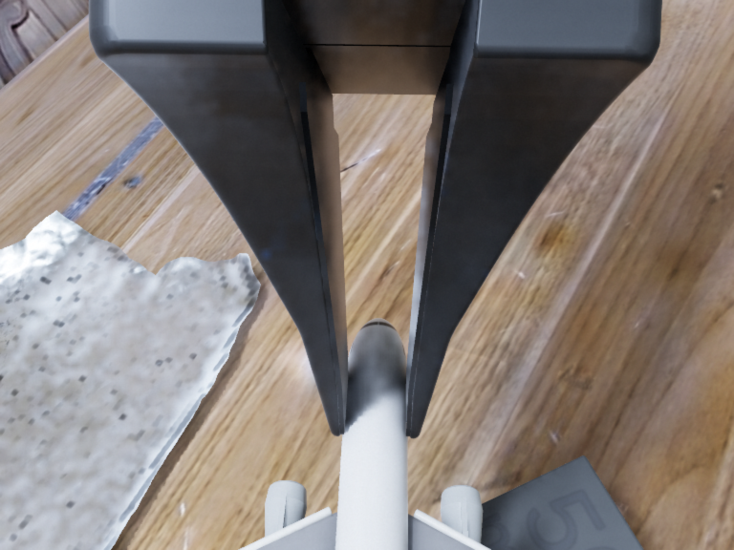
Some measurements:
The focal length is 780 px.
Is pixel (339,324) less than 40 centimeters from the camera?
Yep
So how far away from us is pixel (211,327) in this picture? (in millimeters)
412
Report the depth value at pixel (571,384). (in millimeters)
317
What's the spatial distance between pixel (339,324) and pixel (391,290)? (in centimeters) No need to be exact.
22
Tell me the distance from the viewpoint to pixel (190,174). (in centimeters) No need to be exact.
53
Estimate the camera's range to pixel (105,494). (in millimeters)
361
